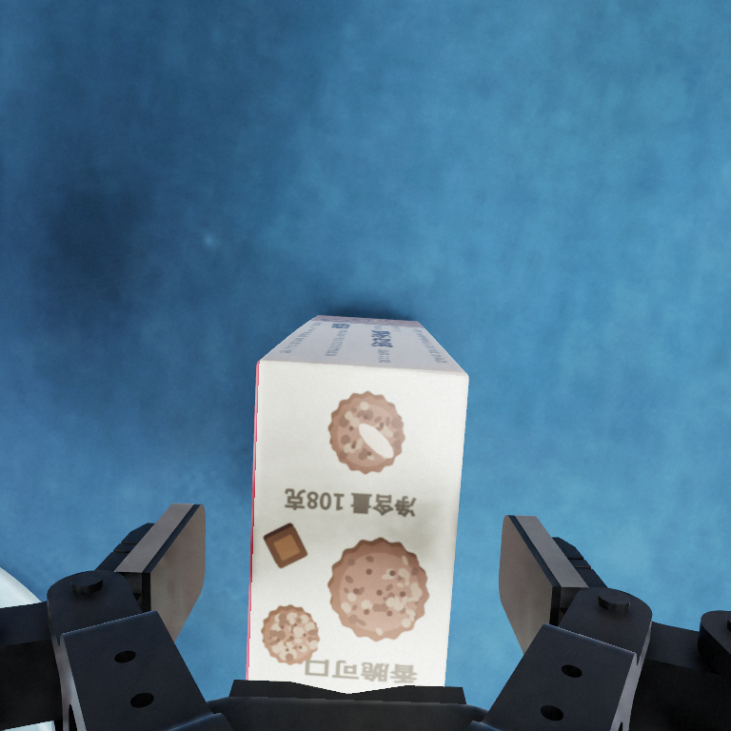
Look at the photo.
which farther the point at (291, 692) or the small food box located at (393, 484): the small food box located at (393, 484)
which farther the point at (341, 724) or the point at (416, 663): the point at (416, 663)
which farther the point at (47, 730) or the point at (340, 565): the point at (47, 730)
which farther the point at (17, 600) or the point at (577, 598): the point at (17, 600)
